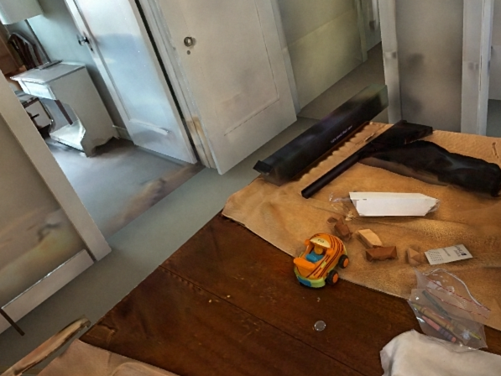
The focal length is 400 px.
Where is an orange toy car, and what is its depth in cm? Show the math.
Location: (317, 258)
Edges: (307, 285), (335, 236)
Apparent size = √((335 - 307)² + (285 - 236)²) = 56 px
Physical size ≈ 11.7 cm
Distance = focal length · physical size / apparent size = 400 · 11.7 / 56 = 83.6 cm
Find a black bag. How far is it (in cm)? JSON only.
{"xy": [488, 185], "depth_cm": 91.0}
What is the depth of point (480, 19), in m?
1.952
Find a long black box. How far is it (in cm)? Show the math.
Location: (365, 107)
Edges: (316, 122), (333, 146)
Apparent size = √((333 - 316)² + (146 - 122)²) = 29 px
Physical size ≈ 9.2 cm
Distance = focal length · physical size / apparent size = 400 · 9.2 / 29 = 126.9 cm
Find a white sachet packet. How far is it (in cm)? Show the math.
Location: (444, 253)
Edges: (427, 257), (468, 250)
Apparent size = √((468 - 427)² + (257 - 250)²) = 42 px
Physical size ≈ 7.9 cm
Distance = focal length · physical size / apparent size = 400 · 7.9 / 42 = 75.2 cm
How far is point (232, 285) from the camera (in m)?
0.878
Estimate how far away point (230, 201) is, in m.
1.096
